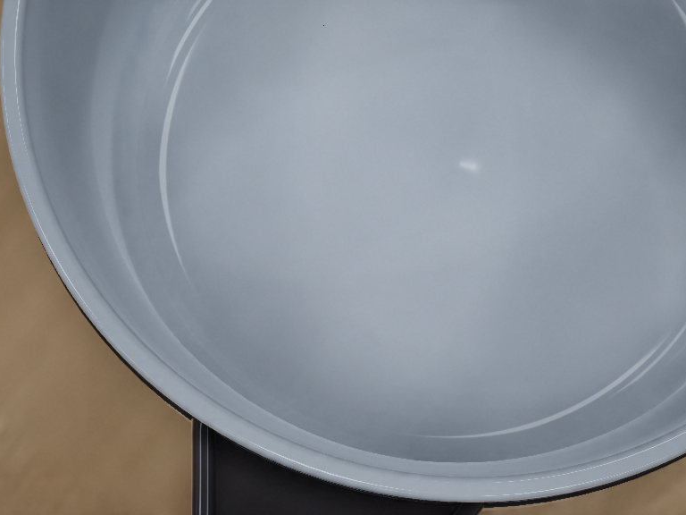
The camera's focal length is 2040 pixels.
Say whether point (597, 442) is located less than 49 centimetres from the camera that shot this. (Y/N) Y
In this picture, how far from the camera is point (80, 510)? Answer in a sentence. Point (80, 510) has a depth from the camera of 31.6 centimetres.
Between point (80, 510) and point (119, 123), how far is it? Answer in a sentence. The real-world distance between point (119, 123) and point (80, 510) is approximately 6.1 centimetres.
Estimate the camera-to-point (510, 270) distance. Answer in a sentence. Point (510, 270) has a depth from the camera of 32.4 centimetres.
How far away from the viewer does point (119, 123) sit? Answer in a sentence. Along the camera's viewing axis, point (119, 123) is 32.3 centimetres out.
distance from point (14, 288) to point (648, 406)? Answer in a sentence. The distance of point (14, 288) from point (648, 406) is about 10.2 centimetres.
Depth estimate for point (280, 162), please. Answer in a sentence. From the lens, point (280, 162) is about 32.8 centimetres away.
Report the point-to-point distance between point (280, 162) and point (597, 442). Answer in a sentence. distance from point (280, 162) to point (597, 442) is roughly 7.6 centimetres
